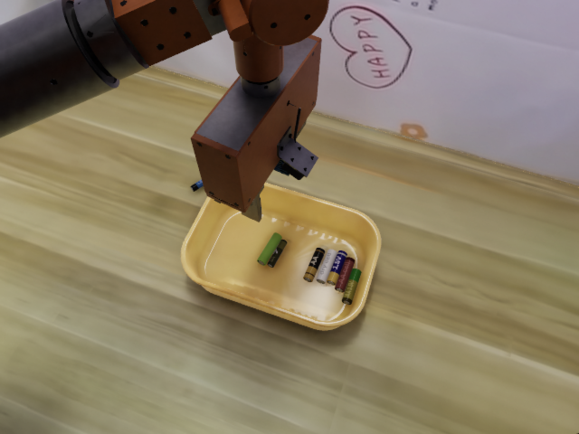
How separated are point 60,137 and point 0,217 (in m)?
0.16

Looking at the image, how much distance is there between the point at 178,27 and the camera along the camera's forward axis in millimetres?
274

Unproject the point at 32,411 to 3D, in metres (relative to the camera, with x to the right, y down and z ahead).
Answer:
(-0.310, 0.235, 0.560)

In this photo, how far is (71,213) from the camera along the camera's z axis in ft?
2.30

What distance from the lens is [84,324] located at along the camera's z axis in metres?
0.61

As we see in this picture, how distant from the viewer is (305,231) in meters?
0.69

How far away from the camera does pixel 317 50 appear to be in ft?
1.44

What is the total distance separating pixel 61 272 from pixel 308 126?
0.45 m

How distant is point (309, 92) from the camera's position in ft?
1.54

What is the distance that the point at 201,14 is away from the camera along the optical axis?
0.27 m

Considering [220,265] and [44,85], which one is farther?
[220,265]

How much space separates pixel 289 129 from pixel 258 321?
0.28 m

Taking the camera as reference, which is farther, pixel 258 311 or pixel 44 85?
pixel 258 311

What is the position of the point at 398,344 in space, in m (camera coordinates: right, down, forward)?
(0.142, 0.165, 0.606)

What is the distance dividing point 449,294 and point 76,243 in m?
0.54

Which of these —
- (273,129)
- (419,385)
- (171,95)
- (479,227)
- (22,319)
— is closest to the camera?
(273,129)

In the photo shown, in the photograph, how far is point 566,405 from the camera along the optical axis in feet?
1.87
